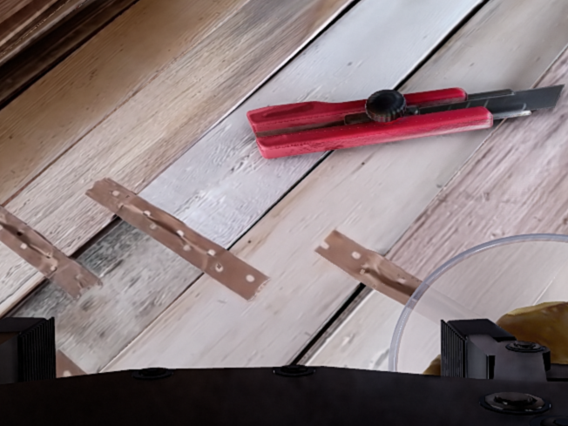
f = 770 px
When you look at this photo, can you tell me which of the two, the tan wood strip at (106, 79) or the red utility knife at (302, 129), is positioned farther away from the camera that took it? tan wood strip
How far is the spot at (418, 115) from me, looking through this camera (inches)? 17.4
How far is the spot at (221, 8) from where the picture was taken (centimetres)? 56.7
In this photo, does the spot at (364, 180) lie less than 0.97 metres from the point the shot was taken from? Yes.
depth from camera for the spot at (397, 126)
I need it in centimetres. 44.0
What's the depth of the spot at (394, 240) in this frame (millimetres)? 405
